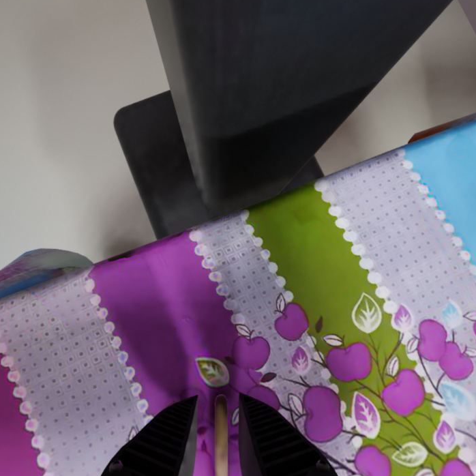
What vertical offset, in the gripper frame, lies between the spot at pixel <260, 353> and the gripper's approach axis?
up 29 millimeters
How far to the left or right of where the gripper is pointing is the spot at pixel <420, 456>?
right 103 millimeters
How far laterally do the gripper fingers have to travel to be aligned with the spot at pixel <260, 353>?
right 23 millimeters
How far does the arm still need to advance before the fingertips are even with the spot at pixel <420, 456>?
9 millimeters
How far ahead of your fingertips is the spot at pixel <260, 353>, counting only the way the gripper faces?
9 millimeters
